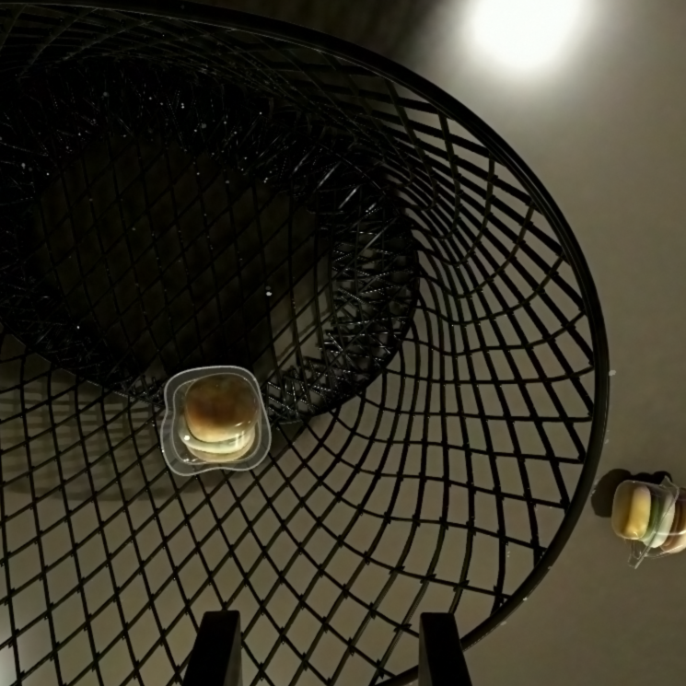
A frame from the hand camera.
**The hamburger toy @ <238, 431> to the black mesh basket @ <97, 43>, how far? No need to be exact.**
12 cm

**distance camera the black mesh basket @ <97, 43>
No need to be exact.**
18 cm

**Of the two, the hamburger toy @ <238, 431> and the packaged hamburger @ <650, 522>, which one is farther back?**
the packaged hamburger

